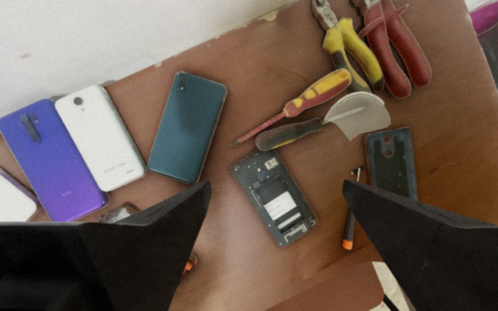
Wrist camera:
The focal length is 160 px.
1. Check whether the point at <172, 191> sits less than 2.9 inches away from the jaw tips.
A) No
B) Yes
A
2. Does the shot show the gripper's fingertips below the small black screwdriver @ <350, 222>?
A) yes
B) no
B
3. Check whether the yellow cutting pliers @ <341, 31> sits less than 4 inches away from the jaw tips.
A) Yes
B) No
B
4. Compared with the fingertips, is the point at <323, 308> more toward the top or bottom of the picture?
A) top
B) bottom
B
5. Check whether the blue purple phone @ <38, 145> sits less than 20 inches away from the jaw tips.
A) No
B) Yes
B
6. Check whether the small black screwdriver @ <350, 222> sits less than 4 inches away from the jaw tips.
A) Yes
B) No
B
